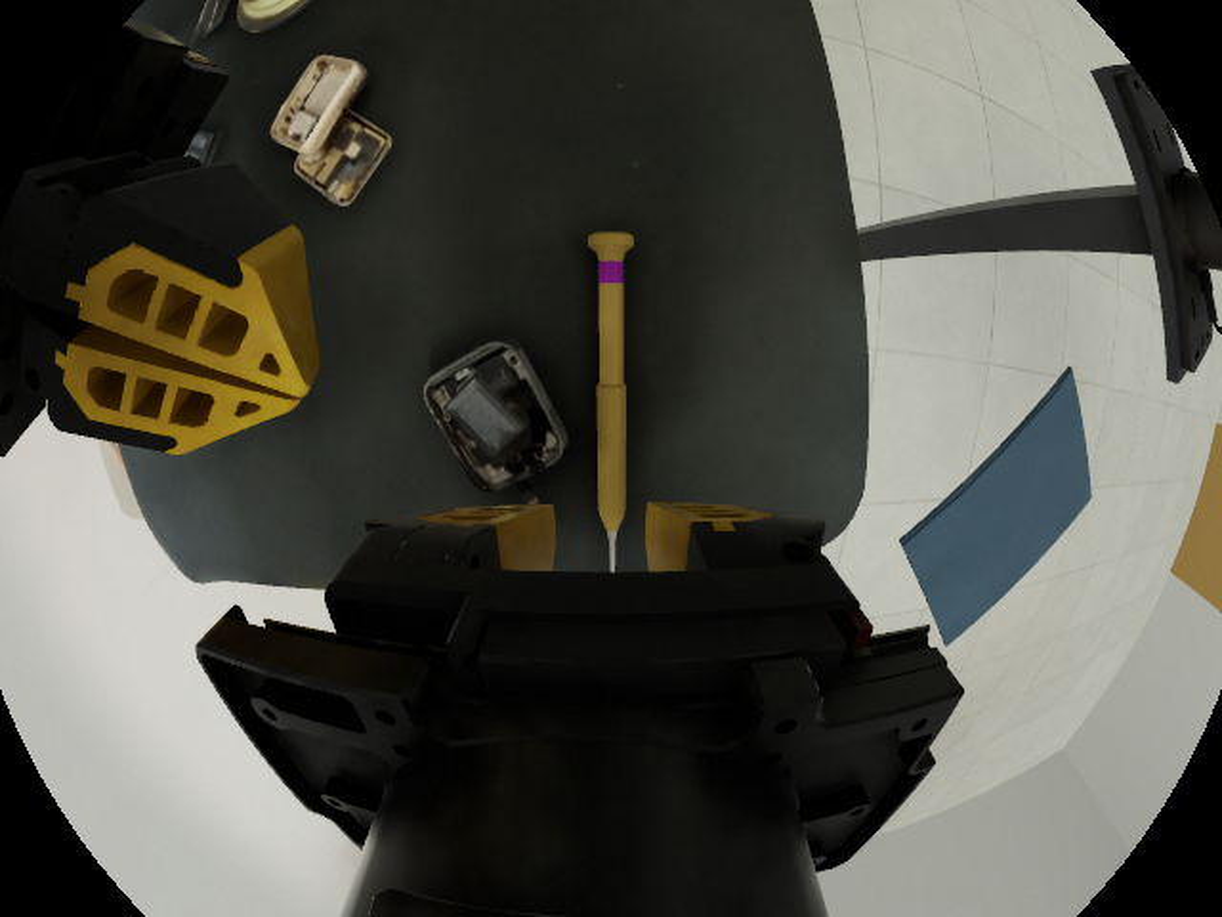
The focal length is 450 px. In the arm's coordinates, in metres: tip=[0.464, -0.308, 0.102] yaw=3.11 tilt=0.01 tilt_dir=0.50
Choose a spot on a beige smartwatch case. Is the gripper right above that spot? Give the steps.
Beige smartwatch case: pixel (321, 96)
Where the gripper would land: (603, 502)
Error right in the image ≈ -0.107 m
Error up in the image ≈ 0.161 m
Image right, in the arm's axes = (cos(yaw), sin(yaw)) = (cos(3.11), sin(3.11)) = (-1.000, 0.032)
Image up, in the arm's axes = (-sin(yaw), cos(yaw)) = (-0.032, -1.000)
Move = error right × image right + error up × image up = -0.107 × (-1.000, 0.032) + 0.161 × (-0.032, -1.000) = (0.102, -0.164) m
Target = tip + move = (0.464, -0.308) + (0.102, -0.164) = (0.566, -0.472) m
Length of the move = √(0.102² + (-0.164)²) = 0.193 m
Lined up (within 0.02 m)? 0.193 ≥ 0.02, so no
